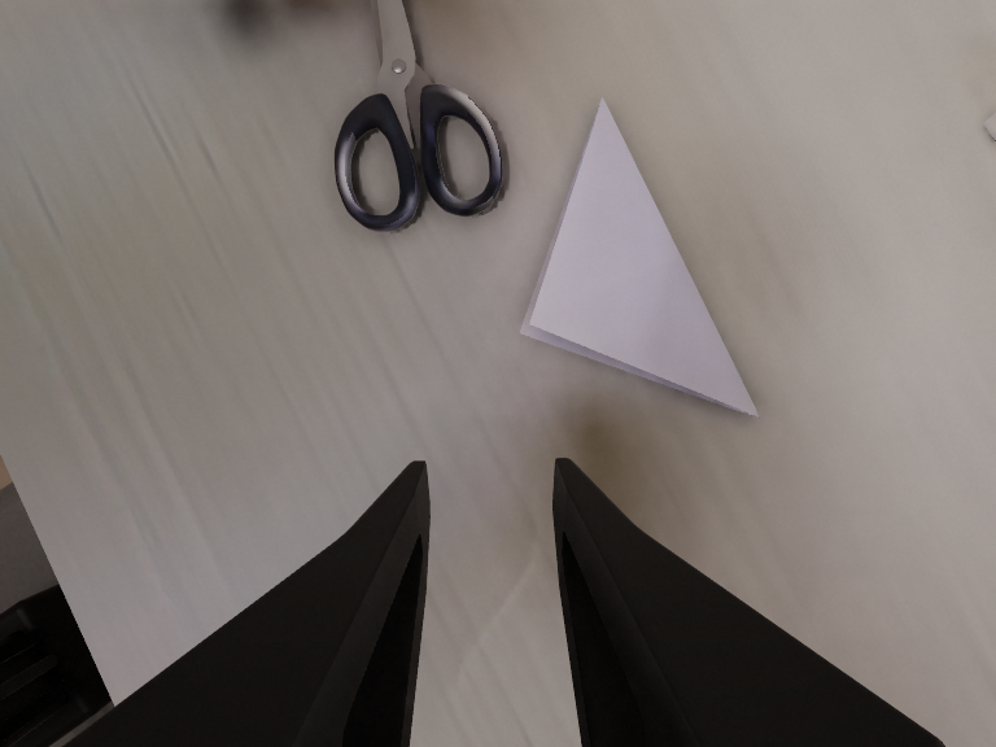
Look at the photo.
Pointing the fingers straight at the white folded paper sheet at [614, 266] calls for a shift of 5 cm right and 1 cm up.
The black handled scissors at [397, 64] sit 18 cm from the gripper's fingertips.
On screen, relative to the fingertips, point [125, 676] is lower.
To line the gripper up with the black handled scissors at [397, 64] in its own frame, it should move 3 cm left and 7 cm up.
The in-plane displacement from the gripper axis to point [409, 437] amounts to 3 cm left and 5 cm down.
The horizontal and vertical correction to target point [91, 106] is 15 cm left and 6 cm up.
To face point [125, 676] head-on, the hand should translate 14 cm left and 12 cm down.
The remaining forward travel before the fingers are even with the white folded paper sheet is 11 cm.
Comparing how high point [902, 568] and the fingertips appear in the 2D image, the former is lower.
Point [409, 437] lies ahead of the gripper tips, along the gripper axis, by 8 cm.
